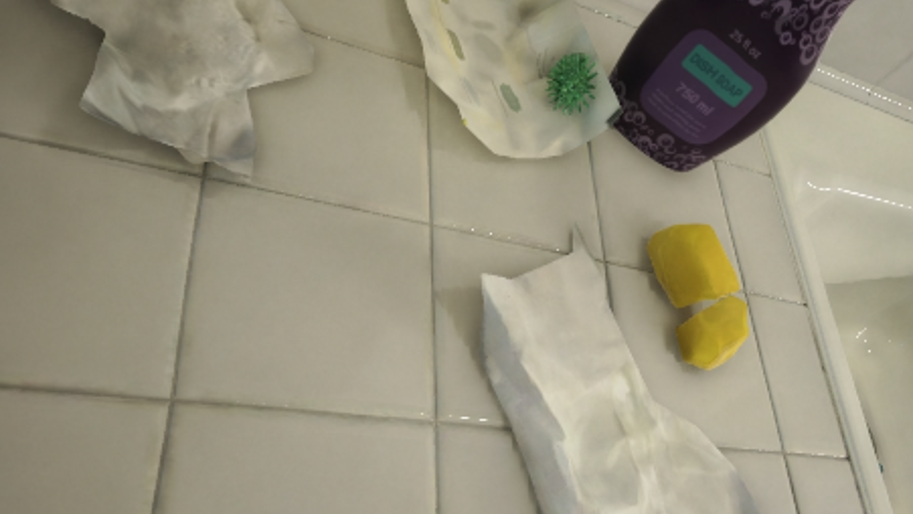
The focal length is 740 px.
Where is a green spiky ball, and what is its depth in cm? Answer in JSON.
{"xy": [573, 79], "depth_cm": 45.5}
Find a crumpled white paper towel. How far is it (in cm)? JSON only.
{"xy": [620, 510], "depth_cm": 35.6}
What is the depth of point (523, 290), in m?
0.391
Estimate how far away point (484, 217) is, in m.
0.410
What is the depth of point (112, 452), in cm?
27.5
